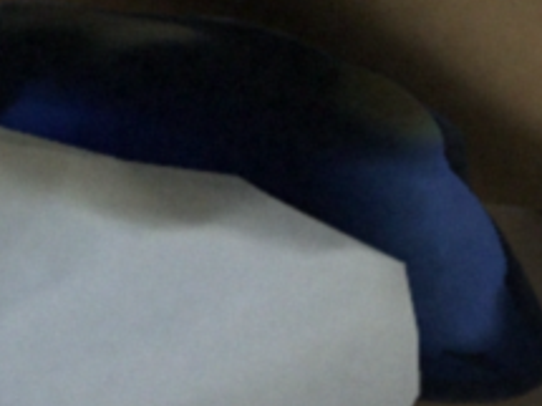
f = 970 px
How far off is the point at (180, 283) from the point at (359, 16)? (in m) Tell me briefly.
The 3D distance between the point at (359, 16) and the point at (180, 283) comes to 0.138 m.
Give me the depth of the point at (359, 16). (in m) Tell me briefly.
In this image, the depth of the point at (359, 16) is roughly 0.302 m.
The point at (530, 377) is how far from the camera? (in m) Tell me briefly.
The distance from the camera to the point at (530, 377) is 0.262 m.
